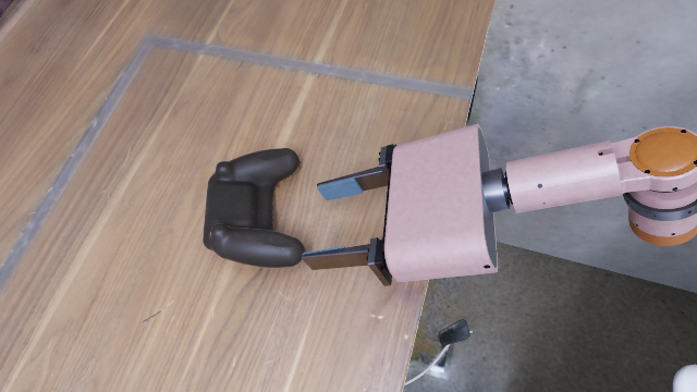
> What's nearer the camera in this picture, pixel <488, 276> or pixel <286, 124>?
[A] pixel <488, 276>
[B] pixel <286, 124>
[B] pixel <286, 124>
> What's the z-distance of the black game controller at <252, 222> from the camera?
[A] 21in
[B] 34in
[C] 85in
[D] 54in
[A] 21in
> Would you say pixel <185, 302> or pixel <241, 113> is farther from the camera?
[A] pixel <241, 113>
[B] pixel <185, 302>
[A] pixel <241, 113>
